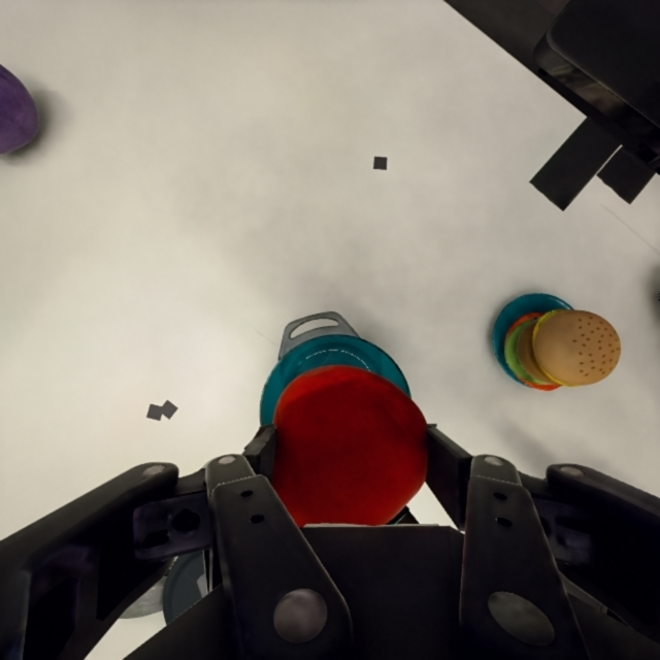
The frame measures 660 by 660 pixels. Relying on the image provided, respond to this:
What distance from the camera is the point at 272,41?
0.983ft

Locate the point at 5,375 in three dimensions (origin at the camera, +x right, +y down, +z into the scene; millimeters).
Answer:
(-336, 48, 273)

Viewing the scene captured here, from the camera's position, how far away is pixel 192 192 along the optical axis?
11.33 inches

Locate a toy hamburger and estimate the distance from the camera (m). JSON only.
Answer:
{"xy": [575, 337], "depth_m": 0.218}

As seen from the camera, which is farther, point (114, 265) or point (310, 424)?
point (114, 265)

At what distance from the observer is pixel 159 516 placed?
0.223 ft

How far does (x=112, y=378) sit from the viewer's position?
27.5cm

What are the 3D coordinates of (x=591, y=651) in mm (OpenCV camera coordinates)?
(32, 39, 32)

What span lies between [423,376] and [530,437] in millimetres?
130

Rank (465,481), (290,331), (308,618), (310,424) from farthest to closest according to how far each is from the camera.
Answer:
1. (290,331)
2. (310,424)
3. (465,481)
4. (308,618)

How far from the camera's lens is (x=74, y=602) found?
0.049 meters

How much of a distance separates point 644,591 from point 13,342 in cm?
45.8

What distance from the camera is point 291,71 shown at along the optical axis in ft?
0.978

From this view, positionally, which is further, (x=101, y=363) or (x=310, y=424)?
(x=101, y=363)

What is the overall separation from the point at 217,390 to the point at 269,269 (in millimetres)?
139

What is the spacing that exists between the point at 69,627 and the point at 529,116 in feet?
1.570

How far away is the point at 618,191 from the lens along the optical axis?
297 millimetres

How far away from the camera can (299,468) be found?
9.7 cm
